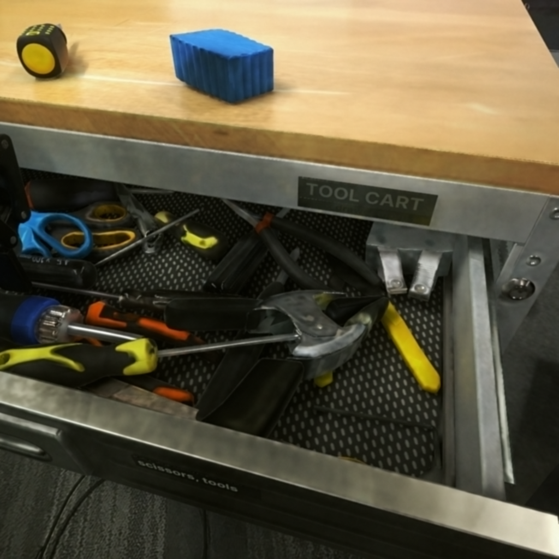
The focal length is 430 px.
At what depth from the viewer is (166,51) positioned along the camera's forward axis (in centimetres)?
39.7

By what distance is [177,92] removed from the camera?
326mm

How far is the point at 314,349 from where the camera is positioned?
25.5 cm

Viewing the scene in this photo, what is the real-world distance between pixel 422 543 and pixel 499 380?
10.6 cm

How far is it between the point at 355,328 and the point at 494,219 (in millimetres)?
116

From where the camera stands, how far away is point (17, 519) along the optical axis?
91.8cm

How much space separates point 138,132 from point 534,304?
1.392 m

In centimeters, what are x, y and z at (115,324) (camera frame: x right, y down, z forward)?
(-11.6, 3.2, 30.3)

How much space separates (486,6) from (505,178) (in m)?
0.379

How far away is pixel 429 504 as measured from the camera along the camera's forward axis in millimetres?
174

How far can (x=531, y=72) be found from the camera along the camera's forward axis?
352 mm

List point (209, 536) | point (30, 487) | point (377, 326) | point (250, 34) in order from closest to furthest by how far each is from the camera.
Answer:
point (377, 326)
point (250, 34)
point (209, 536)
point (30, 487)

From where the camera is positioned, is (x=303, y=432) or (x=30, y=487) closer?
(x=303, y=432)

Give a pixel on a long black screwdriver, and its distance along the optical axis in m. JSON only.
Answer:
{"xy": [84, 273], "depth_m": 0.319}

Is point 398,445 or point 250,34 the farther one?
point 250,34

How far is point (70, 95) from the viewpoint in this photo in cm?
32.4

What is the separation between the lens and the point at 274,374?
0.236m

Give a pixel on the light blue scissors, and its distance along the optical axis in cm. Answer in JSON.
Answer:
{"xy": [36, 229], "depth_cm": 37.0}

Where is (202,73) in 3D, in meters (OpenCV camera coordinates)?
(-0.056, -0.148, 0.309)
